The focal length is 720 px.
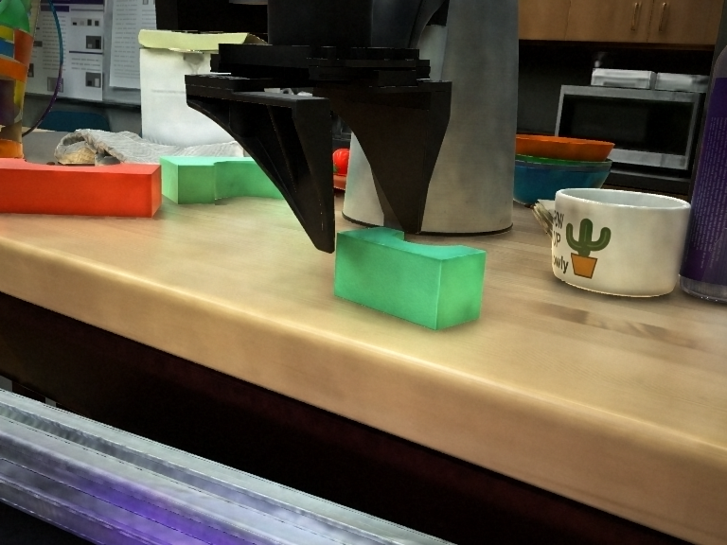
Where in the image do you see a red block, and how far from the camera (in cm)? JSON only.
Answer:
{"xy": [64, 186], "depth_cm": 57.9}

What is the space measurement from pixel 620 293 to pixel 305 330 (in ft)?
0.67

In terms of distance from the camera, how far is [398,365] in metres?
0.32

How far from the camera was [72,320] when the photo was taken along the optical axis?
0.49 m

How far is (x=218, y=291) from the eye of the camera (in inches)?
15.71

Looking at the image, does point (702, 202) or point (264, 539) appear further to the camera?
point (702, 202)

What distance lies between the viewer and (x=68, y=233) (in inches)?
20.53

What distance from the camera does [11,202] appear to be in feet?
1.89

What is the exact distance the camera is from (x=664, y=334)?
372 mm

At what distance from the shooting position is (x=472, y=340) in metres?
0.35

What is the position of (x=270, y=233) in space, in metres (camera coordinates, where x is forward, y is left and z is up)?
(0.565, 0.073, 0.031)

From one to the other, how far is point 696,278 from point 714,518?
0.22m

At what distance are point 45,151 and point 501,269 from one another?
789 millimetres

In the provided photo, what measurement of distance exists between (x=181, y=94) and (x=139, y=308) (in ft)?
1.97

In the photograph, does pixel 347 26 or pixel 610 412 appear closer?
pixel 610 412

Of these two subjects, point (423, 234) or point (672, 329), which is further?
point (423, 234)

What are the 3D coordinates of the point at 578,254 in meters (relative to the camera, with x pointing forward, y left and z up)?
(0.444, -0.132, 0.011)

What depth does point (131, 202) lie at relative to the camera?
59.0cm

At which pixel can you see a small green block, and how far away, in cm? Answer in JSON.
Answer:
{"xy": [428, 274], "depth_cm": 35.3}
